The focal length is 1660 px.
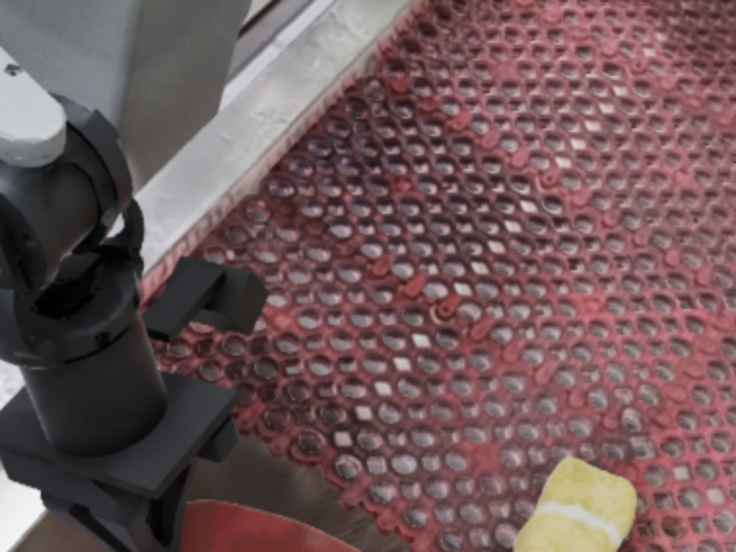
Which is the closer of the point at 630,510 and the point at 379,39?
the point at 630,510

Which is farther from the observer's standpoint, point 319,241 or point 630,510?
point 319,241

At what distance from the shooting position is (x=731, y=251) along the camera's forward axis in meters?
1.090

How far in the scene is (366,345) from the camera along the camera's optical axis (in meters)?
0.978

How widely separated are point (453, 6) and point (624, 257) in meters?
0.236

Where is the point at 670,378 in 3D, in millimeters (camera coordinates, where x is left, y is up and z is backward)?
(-183, -62, -1016)

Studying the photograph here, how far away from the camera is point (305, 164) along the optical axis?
1043 millimetres

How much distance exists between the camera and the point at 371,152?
1.072m

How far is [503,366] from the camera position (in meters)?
0.984

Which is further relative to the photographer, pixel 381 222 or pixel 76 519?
pixel 381 222

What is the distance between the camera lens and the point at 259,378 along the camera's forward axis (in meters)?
0.936

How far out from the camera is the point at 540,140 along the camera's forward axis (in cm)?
110.5

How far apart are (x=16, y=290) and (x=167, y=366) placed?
287mm

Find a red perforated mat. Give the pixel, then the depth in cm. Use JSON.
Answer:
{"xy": [637, 247], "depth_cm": 106.8}

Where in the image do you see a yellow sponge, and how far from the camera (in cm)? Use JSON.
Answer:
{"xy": [569, 498], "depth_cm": 89.4}

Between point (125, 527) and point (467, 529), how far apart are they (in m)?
0.247

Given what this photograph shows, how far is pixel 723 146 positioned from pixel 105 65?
425mm

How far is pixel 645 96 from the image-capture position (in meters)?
1.156

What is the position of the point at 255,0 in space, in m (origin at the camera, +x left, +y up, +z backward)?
(0.159, 0.388, -2.327)
